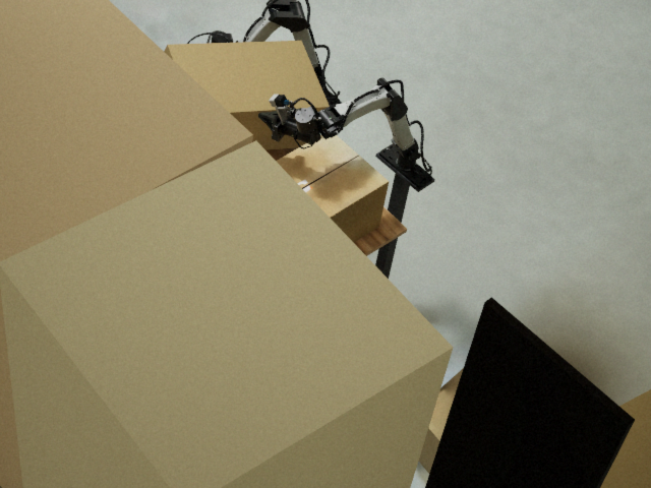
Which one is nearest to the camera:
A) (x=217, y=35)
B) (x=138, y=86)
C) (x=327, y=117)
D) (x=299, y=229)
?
(x=299, y=229)

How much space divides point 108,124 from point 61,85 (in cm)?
14.8

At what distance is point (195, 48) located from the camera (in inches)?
175.21

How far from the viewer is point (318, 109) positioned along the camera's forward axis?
14.851ft

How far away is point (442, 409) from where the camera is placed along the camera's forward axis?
4861 mm

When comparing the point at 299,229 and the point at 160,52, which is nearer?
the point at 299,229

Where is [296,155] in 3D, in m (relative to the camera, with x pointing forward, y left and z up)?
(4.522, 0.093, 0.287)

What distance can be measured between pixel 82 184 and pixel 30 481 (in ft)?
2.615

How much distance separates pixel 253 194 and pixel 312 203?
119 millimetres

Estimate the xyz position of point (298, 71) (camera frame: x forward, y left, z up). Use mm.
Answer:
(4569, 88, 561)

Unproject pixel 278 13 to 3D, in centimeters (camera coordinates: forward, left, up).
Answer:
(465.9, 15.7, 76.4)

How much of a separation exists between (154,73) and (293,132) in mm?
1380

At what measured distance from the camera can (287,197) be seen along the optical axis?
281.6 centimetres

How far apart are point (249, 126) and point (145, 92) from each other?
4.969 feet

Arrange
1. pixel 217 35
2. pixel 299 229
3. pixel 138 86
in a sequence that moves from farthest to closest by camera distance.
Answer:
1. pixel 217 35
2. pixel 138 86
3. pixel 299 229

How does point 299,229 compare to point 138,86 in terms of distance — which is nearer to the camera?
point 299,229

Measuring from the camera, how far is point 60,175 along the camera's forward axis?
2.789 m

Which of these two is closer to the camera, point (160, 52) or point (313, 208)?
point (313, 208)

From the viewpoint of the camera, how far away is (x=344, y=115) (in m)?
4.358

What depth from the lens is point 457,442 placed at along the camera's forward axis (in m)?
3.042

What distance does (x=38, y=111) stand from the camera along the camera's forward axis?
289.4cm

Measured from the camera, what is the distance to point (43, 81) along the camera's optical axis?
295.0 cm

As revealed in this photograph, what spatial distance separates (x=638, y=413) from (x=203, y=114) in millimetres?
1314
